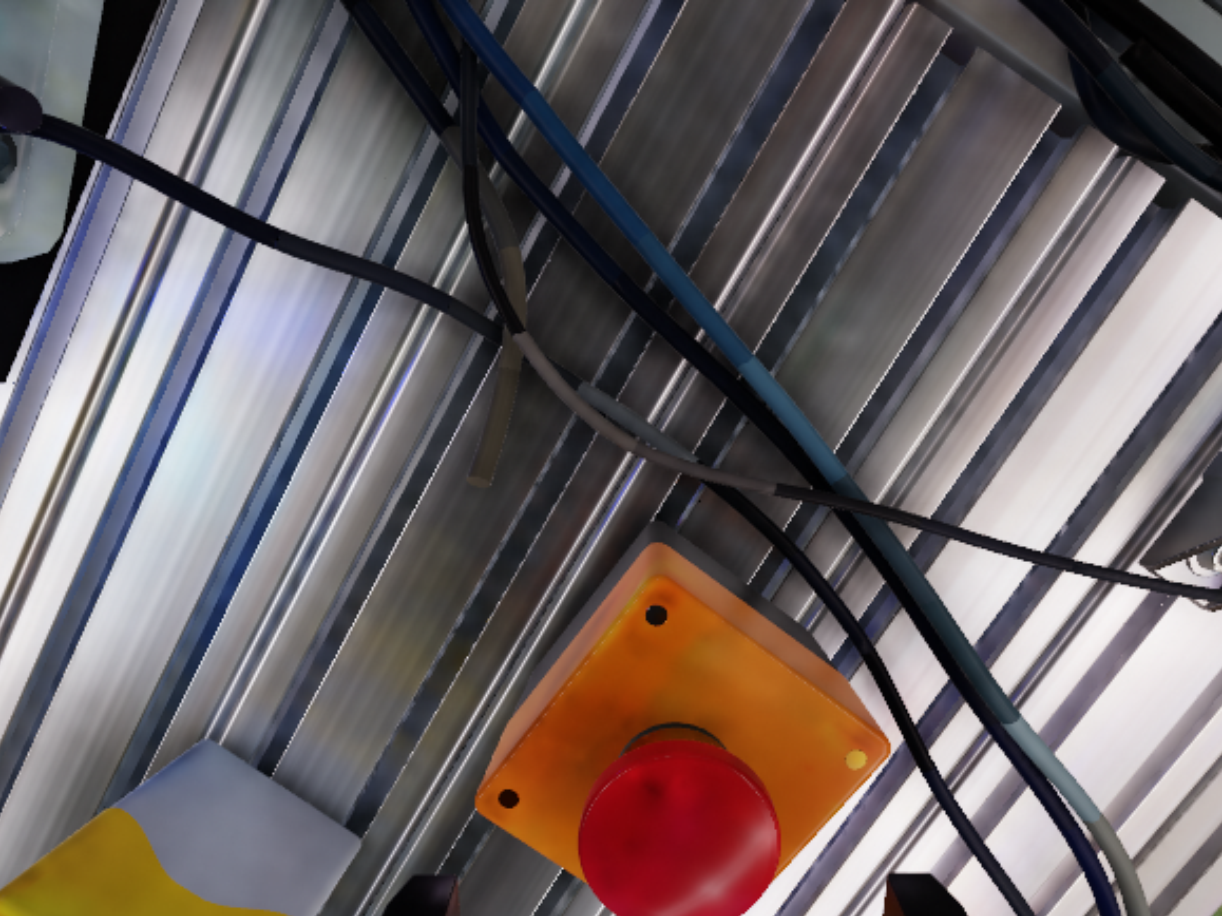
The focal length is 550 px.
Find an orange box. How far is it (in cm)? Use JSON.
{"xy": [712, 798], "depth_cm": 10.3}
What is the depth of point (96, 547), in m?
0.193
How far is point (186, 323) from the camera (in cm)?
17.5
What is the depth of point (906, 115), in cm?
17.2
